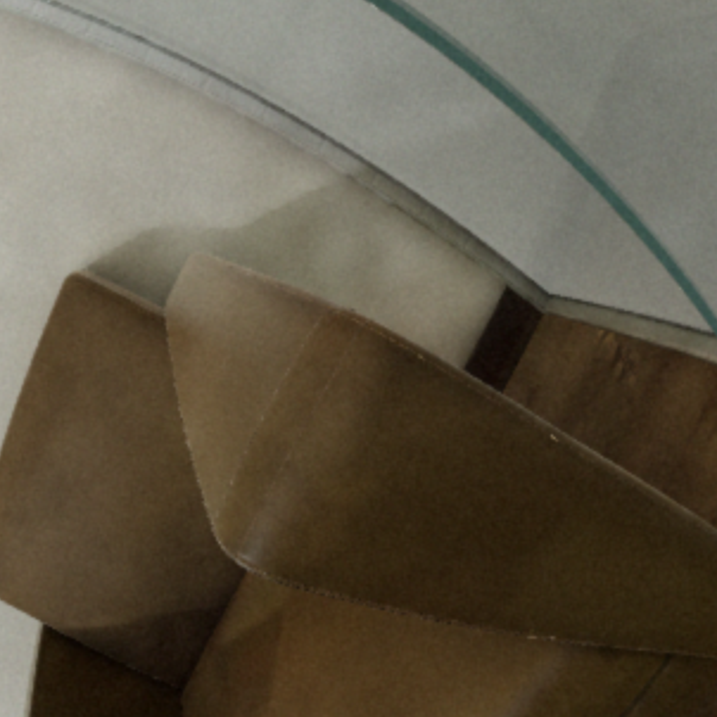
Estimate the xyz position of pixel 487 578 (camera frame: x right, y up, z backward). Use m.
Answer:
(0.061, -0.099, -0.229)

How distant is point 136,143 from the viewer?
789 millimetres

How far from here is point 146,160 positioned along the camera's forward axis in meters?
0.801

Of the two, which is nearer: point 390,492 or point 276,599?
point 390,492

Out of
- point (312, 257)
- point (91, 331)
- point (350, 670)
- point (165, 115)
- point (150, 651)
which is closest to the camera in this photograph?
point (350, 670)

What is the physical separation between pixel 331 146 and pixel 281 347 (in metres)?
0.763

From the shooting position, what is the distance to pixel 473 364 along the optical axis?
1116 mm

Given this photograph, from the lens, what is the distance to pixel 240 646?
607 mm

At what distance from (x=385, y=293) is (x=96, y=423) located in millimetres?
570

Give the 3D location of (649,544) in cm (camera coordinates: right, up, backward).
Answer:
(17.6, -10.5, -27.7)

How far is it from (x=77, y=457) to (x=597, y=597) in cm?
68.1

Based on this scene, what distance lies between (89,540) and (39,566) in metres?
0.111

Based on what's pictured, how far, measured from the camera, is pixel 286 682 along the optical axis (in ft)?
1.609

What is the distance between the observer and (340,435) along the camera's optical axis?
0.604 feet

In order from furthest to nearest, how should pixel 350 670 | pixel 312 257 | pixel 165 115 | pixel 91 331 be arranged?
pixel 312 257
pixel 165 115
pixel 91 331
pixel 350 670

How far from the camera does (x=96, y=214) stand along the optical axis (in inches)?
31.07

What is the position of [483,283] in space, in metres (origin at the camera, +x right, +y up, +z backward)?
(0.257, 0.156, -1.089)

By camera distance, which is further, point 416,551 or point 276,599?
point 276,599

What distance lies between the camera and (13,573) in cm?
68.8

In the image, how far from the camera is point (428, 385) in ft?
0.633

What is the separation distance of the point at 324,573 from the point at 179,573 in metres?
0.628

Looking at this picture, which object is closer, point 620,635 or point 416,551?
point 416,551

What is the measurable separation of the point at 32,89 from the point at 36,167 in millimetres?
140
